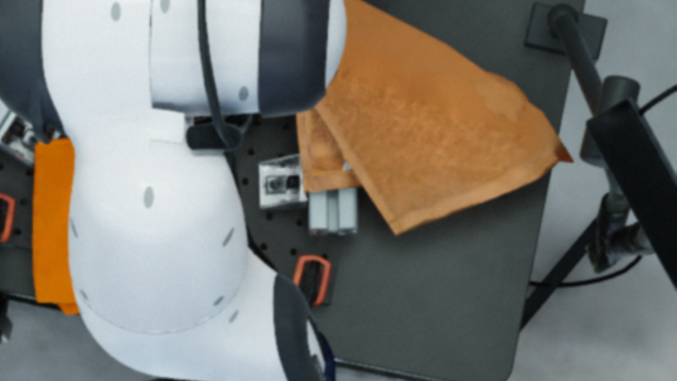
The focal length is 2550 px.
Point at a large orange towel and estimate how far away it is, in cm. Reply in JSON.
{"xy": [441, 115], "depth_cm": 206.3}
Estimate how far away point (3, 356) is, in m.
2.835
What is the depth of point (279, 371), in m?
1.619
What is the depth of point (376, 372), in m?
2.758
